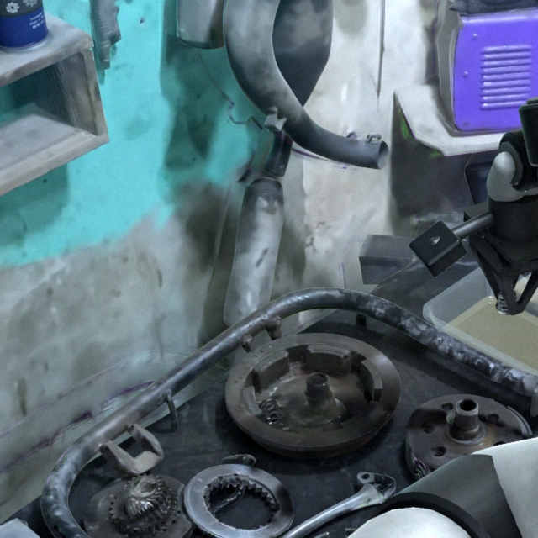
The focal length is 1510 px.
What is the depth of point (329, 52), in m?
2.081
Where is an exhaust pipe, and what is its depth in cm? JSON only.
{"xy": [270, 62], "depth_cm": 186.6}
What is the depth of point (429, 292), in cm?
161.8
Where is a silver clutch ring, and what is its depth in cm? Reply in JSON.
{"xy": [275, 525], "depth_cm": 132.7}
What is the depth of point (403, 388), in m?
1.492
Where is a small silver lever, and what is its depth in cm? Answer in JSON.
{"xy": [370, 488], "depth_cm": 135.5}
